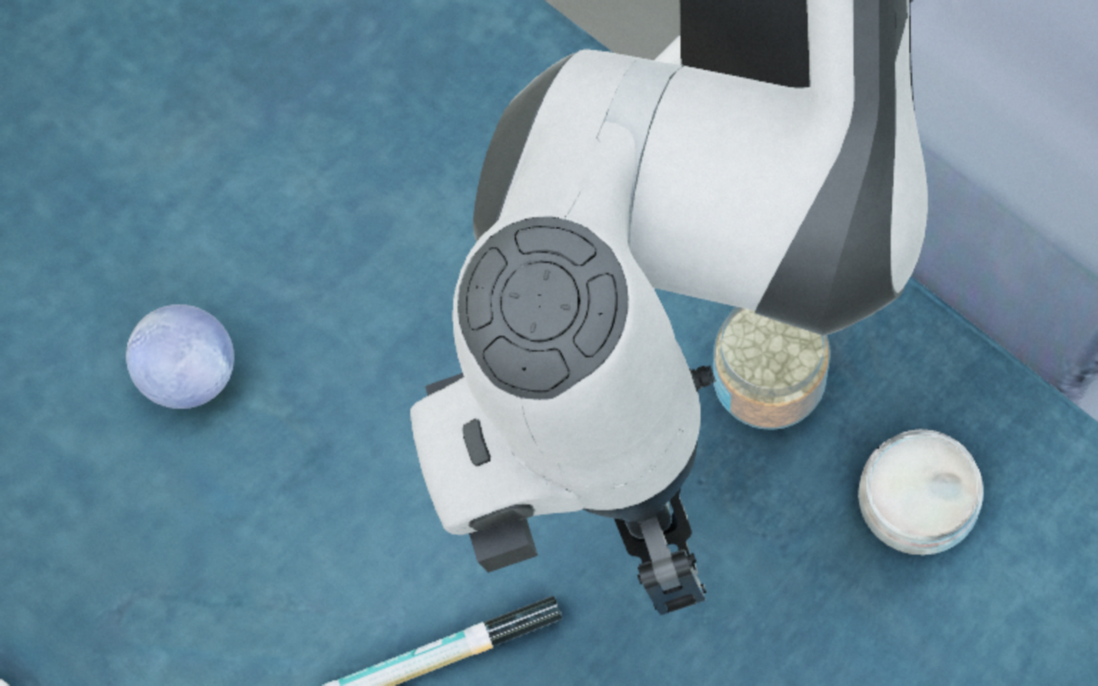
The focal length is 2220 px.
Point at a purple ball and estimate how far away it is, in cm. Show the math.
Pixel: (167, 372)
Edge pixels: (125, 356), (234, 356)
Size in the image = 234 − 125 = 109 px
True size ≈ 6.4 cm
Depth = focal length × true size / size in the image = 2220 × 6.4 / 109 = 130.3 cm
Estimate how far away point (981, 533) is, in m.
1.30
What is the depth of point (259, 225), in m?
1.40
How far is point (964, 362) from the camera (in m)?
1.34
